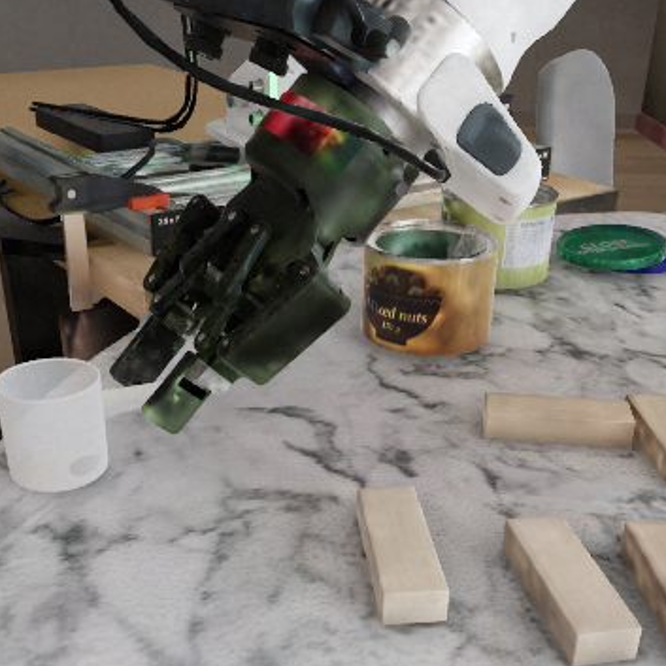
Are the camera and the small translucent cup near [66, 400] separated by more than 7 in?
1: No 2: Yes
2
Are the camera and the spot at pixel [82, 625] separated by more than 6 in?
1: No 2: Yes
2
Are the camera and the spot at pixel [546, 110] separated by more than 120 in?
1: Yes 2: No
2
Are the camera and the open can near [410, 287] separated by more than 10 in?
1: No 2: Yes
2
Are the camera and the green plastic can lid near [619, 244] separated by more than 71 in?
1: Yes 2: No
2
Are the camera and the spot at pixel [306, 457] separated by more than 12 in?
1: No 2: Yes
2
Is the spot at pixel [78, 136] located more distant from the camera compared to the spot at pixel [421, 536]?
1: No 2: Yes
2
